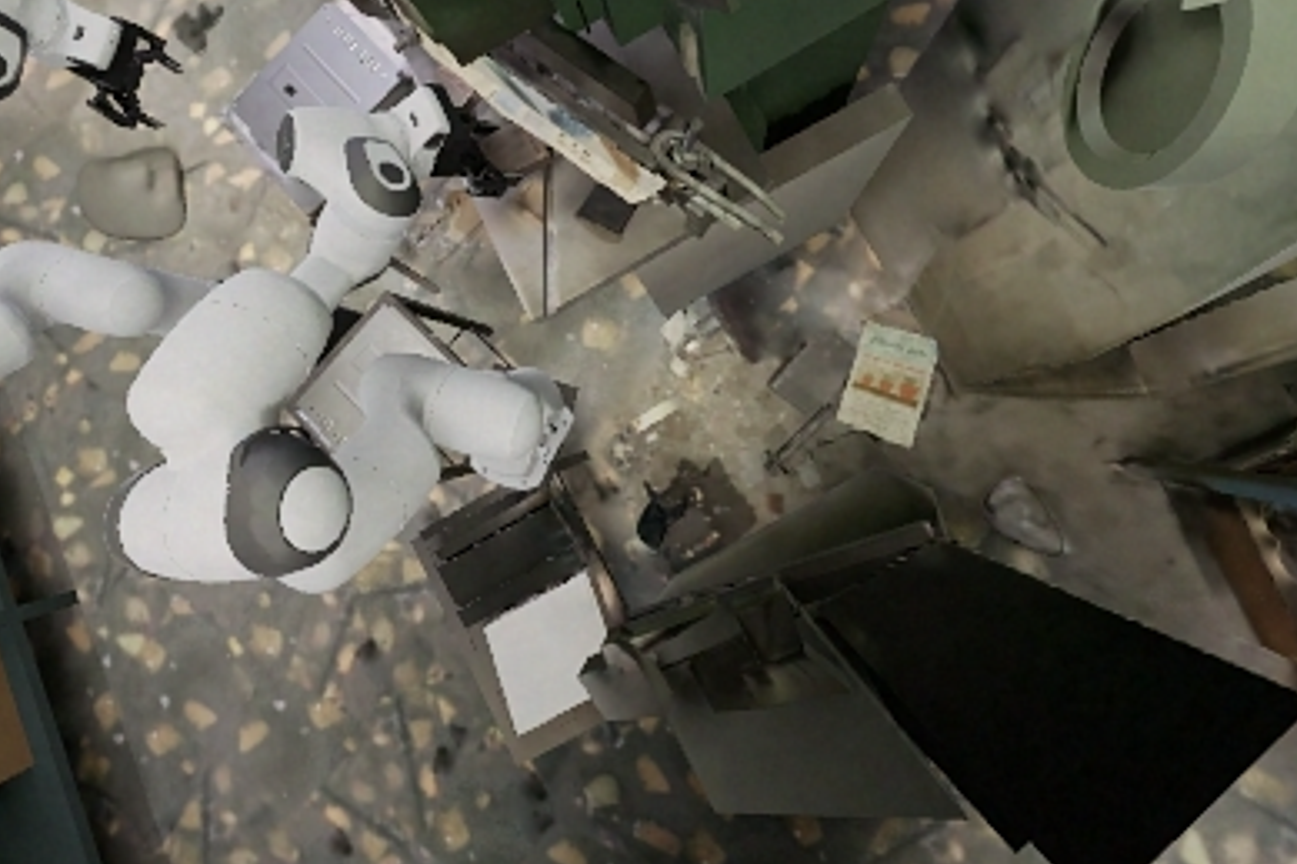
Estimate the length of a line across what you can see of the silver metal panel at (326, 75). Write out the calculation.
True size ≈ 30.1 cm
Edge pixels: (260, 142), (366, 36)
Size in pixels = √((366 - 260)² + (142 - 36)²) = 150 px
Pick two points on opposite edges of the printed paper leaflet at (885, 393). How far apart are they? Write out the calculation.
True size ≈ 28.5 cm
Edge pixels: (873, 432), (906, 332)
Size in pixels = √((906 - 873)² + (432 - 332)²) = 105 px
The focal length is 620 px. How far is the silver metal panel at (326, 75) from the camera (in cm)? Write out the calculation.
Distance from the camera = focal length · true size / size in pixels = 620 · 30.1 / 150 = 124.4 cm
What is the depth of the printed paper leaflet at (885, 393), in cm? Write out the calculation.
Distance from the camera = focal length · true size / size in pixels = 620 · 28.5 / 105 = 168.3 cm
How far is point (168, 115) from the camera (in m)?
2.07
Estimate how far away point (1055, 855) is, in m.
1.06
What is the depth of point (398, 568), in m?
1.82
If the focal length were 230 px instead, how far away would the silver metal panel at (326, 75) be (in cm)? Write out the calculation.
Distance from the camera = focal length · true size / size in pixels = 230 · 30.1 / 150 = 46.2 cm
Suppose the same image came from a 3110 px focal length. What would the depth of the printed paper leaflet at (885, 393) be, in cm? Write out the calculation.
Distance from the camera = focal length · true size / size in pixels = 3110 · 28.5 / 105 = 844.1 cm
